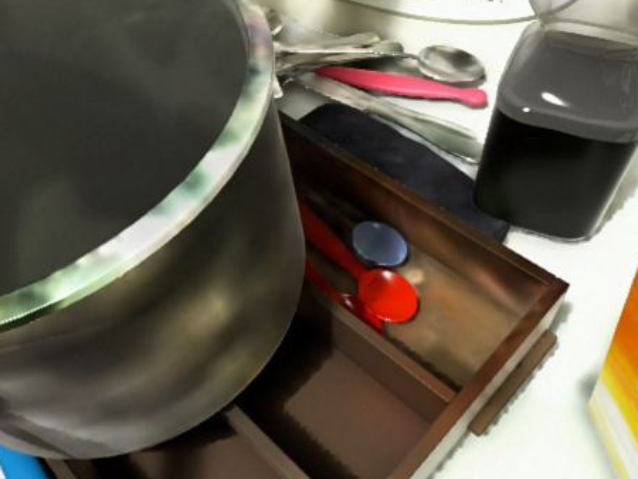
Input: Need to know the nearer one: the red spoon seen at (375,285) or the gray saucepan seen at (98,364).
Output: Between the red spoon seen at (375,285) and the gray saucepan seen at (98,364), the one that comes first in depth is the gray saucepan.
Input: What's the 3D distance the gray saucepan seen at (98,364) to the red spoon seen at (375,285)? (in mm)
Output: As the crow flies, the gray saucepan seen at (98,364) to the red spoon seen at (375,285) is 171mm.
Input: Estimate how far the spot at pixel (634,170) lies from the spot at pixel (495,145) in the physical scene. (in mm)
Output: The Euclidean distance from the spot at pixel (495,145) to the spot at pixel (634,170) measures 138mm.
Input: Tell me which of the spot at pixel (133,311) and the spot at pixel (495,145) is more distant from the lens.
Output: Out of the spot at pixel (133,311) and the spot at pixel (495,145), the one further from the camera is the spot at pixel (495,145).
